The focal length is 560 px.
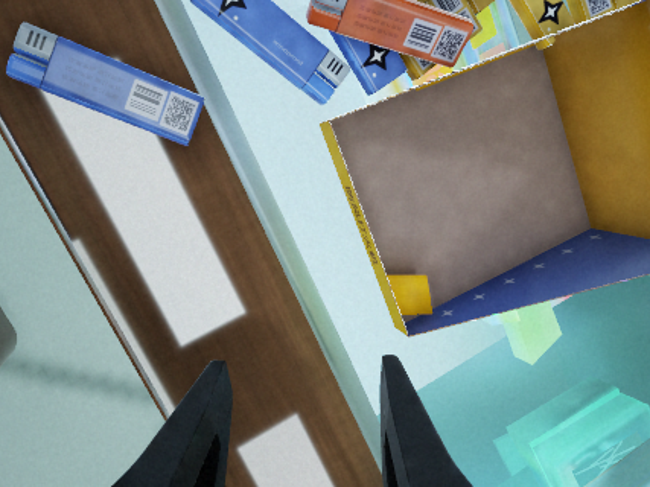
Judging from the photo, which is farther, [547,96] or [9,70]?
[547,96]

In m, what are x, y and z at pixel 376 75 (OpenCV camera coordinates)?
(0.027, -0.088, 0.292)

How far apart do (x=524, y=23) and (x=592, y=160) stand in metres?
0.091

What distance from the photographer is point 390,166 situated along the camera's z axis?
12.23 inches

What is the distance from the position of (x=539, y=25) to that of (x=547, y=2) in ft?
0.045

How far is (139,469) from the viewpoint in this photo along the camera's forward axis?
3.48 inches

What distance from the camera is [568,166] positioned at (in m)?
0.346

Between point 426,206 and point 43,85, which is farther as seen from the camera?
point 426,206

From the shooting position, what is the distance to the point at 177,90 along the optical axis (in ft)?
0.866

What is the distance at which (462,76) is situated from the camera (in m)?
0.318

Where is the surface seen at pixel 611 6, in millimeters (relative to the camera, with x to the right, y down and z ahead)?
(172, -142, 330)

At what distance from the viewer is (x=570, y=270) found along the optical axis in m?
0.313

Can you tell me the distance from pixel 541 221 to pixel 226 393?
27.6 centimetres

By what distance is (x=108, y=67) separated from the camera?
0.834 feet

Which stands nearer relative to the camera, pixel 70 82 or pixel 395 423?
pixel 395 423

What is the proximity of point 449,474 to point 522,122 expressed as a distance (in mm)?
290

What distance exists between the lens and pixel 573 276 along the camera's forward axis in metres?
0.305

